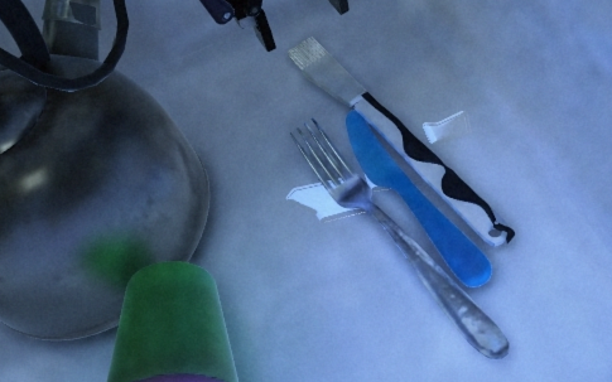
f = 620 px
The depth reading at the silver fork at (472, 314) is 0.375 metres.
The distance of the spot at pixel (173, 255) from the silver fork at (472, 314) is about 0.200 metres.
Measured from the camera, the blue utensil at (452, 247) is 0.393 metres away.
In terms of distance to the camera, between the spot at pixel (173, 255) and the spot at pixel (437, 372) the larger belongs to the spot at pixel (173, 255).
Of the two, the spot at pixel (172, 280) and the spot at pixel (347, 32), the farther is the spot at pixel (347, 32).
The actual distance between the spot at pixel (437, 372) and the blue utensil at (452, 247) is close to 0.078 metres.
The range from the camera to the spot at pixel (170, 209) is 0.410 metres.
